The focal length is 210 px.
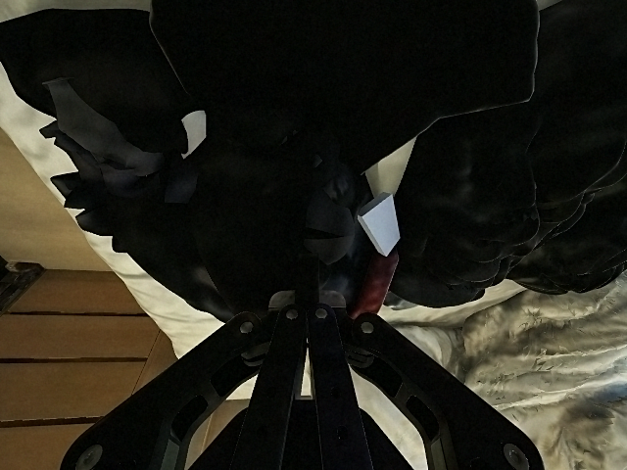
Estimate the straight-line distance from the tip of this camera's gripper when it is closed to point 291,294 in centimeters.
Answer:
3.1

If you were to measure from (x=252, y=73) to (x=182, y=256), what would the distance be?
0.374 ft

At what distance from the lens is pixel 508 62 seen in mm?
111

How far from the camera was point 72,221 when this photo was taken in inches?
43.14

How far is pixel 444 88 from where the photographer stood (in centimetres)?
12.3

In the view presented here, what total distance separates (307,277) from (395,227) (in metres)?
0.176

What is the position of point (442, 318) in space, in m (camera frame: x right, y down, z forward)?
(0.356, 0.232, 0.593)

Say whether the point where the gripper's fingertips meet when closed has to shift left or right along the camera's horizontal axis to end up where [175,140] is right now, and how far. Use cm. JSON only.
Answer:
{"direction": "left", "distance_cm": 7.9}

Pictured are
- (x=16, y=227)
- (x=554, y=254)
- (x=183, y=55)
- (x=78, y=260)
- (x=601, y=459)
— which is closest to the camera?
(x=183, y=55)

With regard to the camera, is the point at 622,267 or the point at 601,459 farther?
the point at 601,459

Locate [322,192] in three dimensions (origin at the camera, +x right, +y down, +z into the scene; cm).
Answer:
(0.7, -3.1, 15.6)

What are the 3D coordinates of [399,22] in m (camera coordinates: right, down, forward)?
(0.040, -0.098, 0.099)

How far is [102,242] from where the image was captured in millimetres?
318

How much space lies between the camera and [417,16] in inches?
3.80

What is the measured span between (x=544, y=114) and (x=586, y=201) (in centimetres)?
13.7

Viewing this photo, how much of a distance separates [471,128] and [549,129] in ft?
0.197

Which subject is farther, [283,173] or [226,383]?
[283,173]

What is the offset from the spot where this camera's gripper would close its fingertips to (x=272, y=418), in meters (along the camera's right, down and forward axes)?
(-0.008, 0.031, -0.076)

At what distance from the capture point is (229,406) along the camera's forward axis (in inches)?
49.63

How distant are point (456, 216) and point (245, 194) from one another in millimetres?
213

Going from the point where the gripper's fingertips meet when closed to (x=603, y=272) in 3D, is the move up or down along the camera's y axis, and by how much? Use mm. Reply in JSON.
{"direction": "down", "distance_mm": 39}

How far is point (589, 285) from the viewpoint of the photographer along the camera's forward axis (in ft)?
1.122

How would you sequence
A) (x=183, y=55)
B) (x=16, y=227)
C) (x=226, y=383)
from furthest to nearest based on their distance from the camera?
(x=16, y=227)
(x=183, y=55)
(x=226, y=383)

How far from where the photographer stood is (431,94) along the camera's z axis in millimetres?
124

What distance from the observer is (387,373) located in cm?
9.1

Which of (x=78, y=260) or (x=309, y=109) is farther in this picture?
(x=78, y=260)

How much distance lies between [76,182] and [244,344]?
19.6cm
